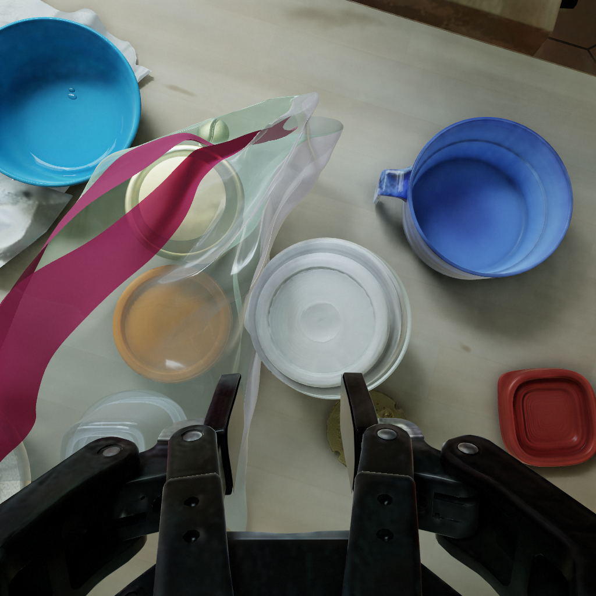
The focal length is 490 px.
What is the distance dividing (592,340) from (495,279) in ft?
0.28

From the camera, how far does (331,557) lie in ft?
0.28

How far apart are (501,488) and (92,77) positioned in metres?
0.39

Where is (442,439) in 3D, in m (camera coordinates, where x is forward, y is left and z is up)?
(0.349, -0.104, -0.101)

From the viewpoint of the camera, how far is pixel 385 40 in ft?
1.26

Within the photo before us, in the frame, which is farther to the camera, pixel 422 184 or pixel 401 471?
pixel 422 184

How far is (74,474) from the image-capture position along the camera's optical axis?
105 millimetres

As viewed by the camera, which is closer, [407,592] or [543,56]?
[407,592]

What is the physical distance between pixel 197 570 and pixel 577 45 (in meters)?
1.70

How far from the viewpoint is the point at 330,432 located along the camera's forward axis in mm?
345

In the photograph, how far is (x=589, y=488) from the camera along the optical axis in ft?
1.14

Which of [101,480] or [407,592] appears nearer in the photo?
[407,592]

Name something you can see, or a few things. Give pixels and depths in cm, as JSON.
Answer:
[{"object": "blue cup", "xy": [510, 219], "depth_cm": 36.4}, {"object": "small red lid", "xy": [549, 409], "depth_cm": 34.7}]

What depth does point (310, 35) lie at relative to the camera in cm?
38.4

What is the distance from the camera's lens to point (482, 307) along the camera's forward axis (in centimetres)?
36.1

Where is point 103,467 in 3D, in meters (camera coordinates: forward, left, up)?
(0.107, 0.043, -0.037)

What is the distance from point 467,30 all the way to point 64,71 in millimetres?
369

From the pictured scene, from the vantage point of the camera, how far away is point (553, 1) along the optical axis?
0.45 metres
